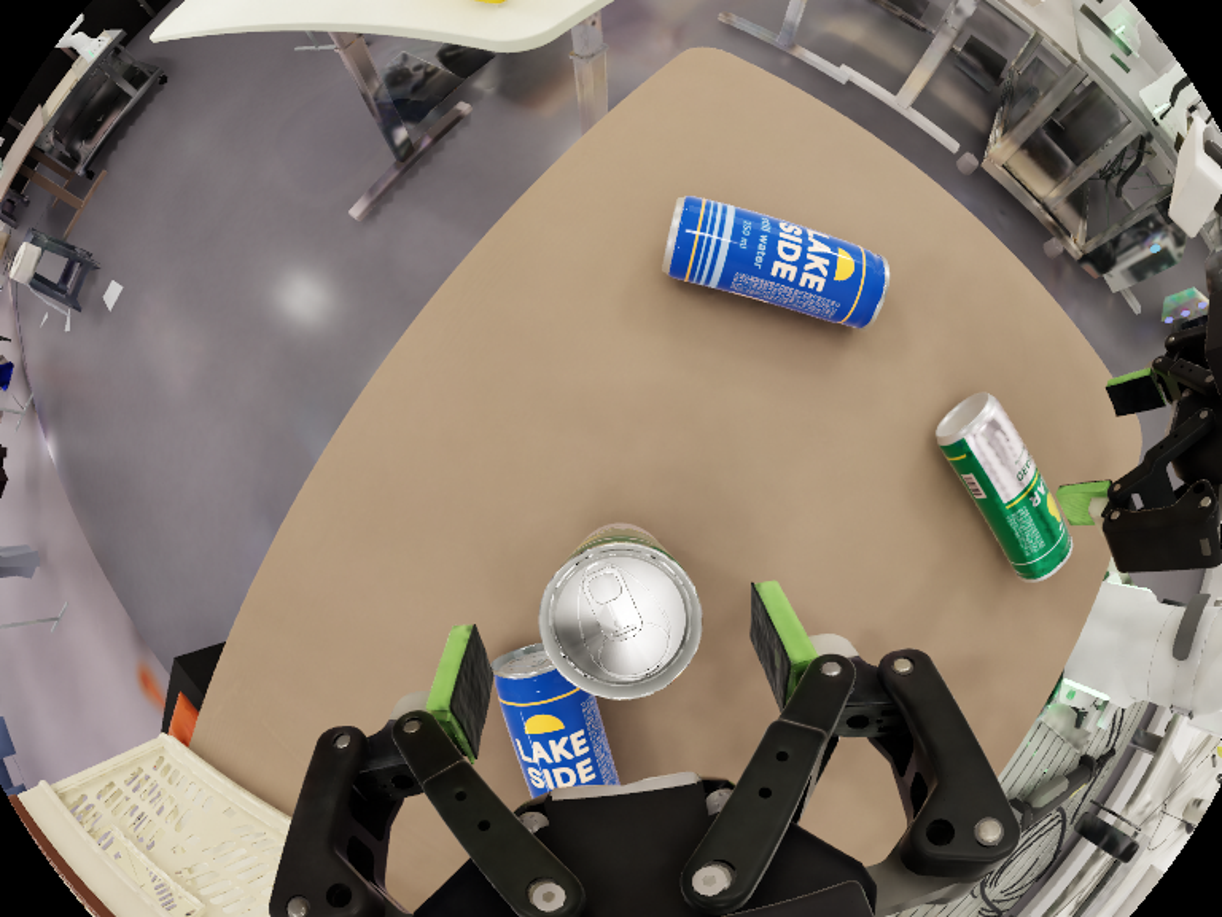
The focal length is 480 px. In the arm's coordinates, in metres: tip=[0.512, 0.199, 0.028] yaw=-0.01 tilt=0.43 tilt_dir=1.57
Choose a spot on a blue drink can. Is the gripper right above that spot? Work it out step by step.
Blue drink can: at (694, 242)
Spot straight below the gripper: (614, 567)
Gap right in the image: about 0.070 m
Gap up in the image: about 0.170 m
Image right, in the arm's axes = (cos(yaw), sin(yaw)) = (cos(-0.01), sin(-0.01)) = (1.000, -0.010)
Image up, in the arm's axes = (-sin(yaw), cos(yaw)) = (0.010, 1.000)
Move = gap right * image right + gap up * image up = 0.070 * (1.000, -0.010) + 0.170 * (0.010, 1.000) = (0.072, 0.169) m
Goal = tip + move = (0.512, 0.199) + (0.072, 0.169) = (0.584, 0.368) m
Length of the move = sqrt(0.072^2 + 0.169^2) = 0.184 m
Lined up (within 0.02 m)? 0.184 >= 0.02, so no
